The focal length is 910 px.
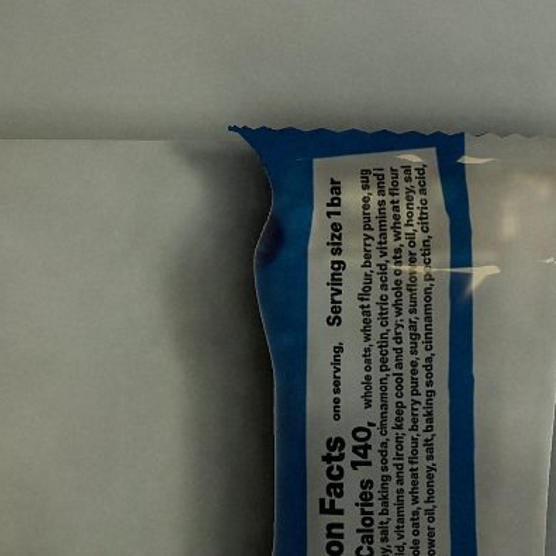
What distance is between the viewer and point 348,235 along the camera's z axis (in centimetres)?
12.6

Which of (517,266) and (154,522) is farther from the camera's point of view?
(154,522)

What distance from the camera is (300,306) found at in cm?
12.7

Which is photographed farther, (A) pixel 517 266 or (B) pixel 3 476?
(B) pixel 3 476

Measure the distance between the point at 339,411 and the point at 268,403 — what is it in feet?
0.058

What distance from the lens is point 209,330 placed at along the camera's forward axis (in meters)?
0.141

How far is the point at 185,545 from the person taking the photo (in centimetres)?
14.5

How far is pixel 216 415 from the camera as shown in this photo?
0.468 feet

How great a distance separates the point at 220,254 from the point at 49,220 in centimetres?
2.6

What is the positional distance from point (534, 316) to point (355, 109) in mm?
42

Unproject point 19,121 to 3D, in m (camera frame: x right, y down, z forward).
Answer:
(-0.039, -0.024, 0.143)

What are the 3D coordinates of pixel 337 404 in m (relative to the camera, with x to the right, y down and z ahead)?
(0.008, 0.018, 0.127)

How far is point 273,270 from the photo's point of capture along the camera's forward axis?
0.418ft

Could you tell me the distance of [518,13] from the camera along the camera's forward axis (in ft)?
0.449

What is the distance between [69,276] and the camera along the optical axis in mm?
142

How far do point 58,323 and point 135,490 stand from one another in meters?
0.029

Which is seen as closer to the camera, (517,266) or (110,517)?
(517,266)
